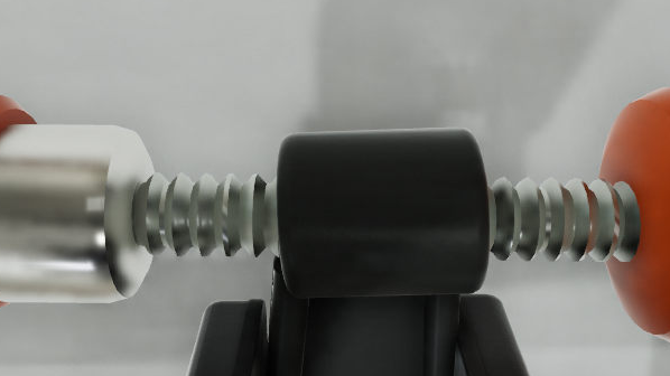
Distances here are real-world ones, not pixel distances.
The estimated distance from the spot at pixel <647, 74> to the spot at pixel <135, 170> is 0.083 meters.
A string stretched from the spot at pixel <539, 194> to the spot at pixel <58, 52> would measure 0.079 meters.
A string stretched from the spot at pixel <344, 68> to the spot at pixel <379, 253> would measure 0.051 meters.
